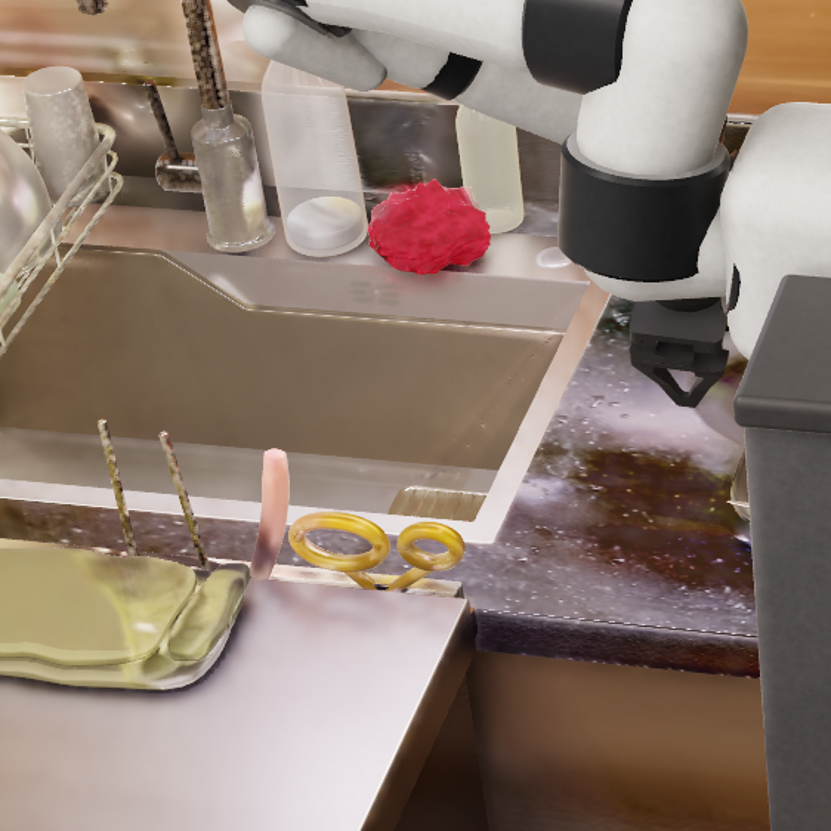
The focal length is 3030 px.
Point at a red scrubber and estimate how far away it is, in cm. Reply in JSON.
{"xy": [433, 221], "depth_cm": 257.9}
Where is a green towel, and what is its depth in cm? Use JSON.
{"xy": [161, 633], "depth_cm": 216.1}
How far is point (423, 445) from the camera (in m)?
2.71
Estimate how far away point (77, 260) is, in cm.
266.2
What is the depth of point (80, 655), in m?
2.15
